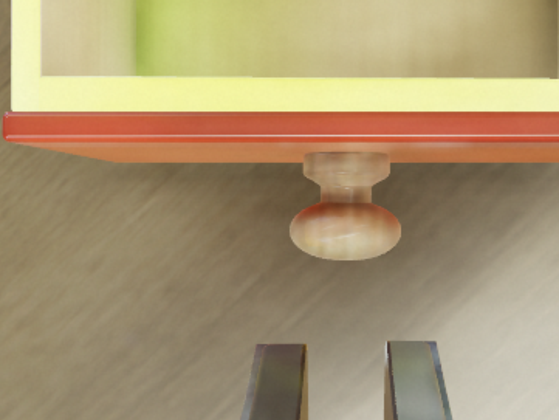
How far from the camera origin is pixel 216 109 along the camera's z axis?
0.172 meters

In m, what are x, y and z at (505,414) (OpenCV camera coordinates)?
(0.059, 0.054, 0.263)

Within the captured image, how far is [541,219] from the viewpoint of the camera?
26.3 centimetres

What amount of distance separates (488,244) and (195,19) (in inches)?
3.71

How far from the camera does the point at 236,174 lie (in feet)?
0.877

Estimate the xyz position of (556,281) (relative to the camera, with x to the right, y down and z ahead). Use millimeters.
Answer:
(72, 19, 263)

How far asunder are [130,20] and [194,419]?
103mm

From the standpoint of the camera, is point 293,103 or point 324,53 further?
point 324,53

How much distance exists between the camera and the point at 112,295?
0.269 meters

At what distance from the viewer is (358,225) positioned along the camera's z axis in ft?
0.653

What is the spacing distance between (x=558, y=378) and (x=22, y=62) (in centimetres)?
16.2

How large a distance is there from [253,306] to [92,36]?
90 millimetres

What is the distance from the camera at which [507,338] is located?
263 mm

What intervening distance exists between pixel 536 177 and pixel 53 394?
0.454 ft

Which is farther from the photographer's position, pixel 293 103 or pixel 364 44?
pixel 364 44

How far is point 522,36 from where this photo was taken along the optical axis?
247 millimetres

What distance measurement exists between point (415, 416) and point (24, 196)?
173 mm

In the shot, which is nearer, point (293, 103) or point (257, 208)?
point (293, 103)

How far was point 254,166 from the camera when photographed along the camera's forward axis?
267 mm

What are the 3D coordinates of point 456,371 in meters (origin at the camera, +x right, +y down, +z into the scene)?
(0.046, 0.042, 0.264)

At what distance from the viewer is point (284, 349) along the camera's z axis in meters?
0.143
